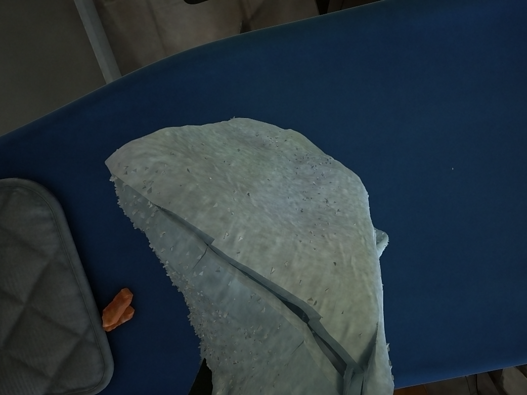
[request] Say how far the tool tip is from the small orange chunks.
Options: 0.428 metres | 0.206 metres
[reply] 0.206 metres
